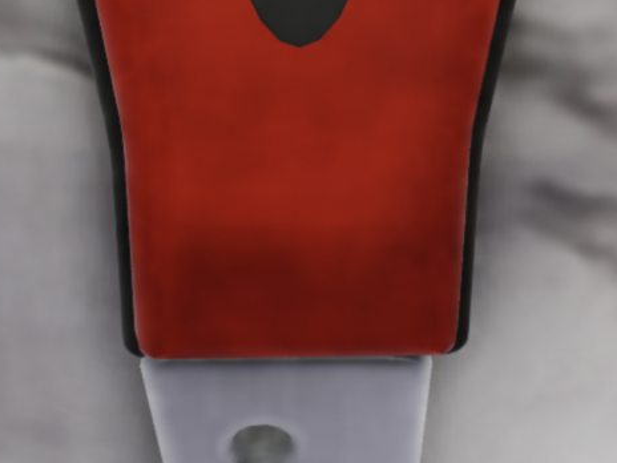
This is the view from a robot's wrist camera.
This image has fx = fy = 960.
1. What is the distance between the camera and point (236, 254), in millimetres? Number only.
71
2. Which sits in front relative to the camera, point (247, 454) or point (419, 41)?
point (419, 41)
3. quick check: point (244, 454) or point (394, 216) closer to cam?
point (394, 216)
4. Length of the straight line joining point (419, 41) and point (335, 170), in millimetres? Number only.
11
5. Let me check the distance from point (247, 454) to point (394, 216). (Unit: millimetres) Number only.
34
